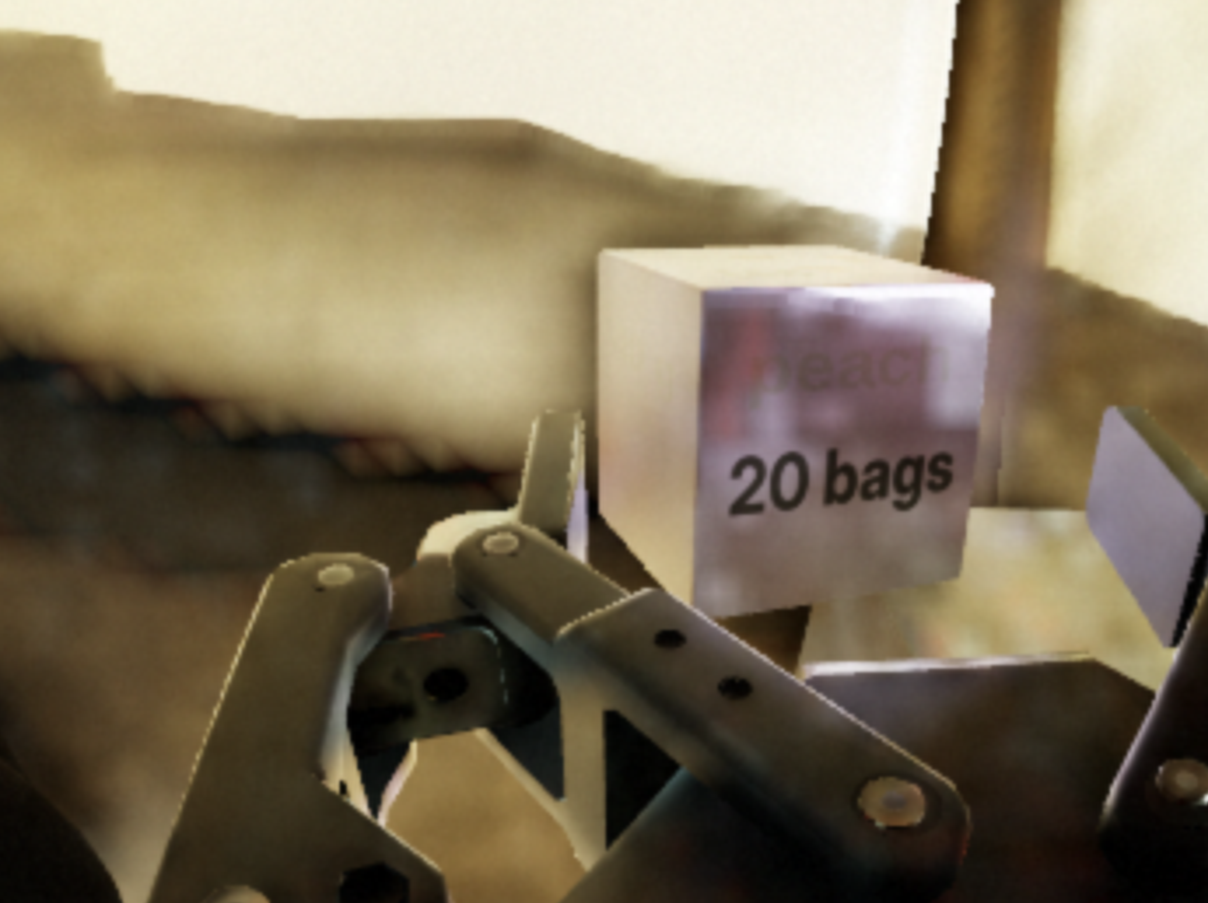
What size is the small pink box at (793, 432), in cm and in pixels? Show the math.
True size ≈ 7.2 cm
Endpoints: (598, 432), (980, 432)
Size in the image = 980 − 598 = 382 px
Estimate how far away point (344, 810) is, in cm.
8.0
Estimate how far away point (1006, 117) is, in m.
0.232
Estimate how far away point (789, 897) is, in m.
0.074
